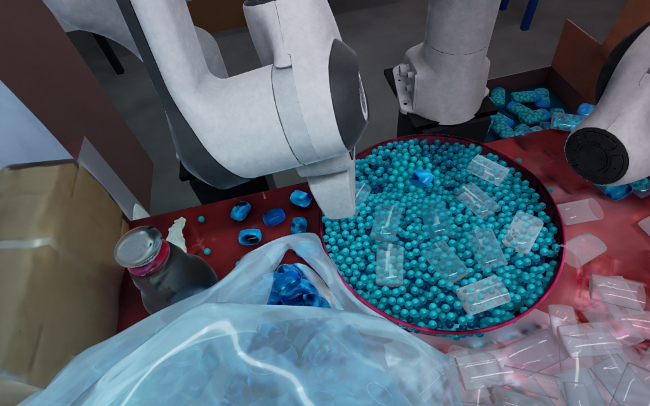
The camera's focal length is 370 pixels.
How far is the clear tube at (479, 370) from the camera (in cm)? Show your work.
True size: about 5.5 cm
Endpoints: (460, 374), (510, 365)
Size in the image = sqrt((510 - 460)^2 + (374 - 365)^2) = 51 px
Distance from the camera = focal length * true size / size in the image = 370 * 5.5 / 51 = 39.9 cm
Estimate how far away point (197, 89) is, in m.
0.311
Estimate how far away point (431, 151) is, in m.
0.635
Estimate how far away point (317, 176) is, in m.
0.433
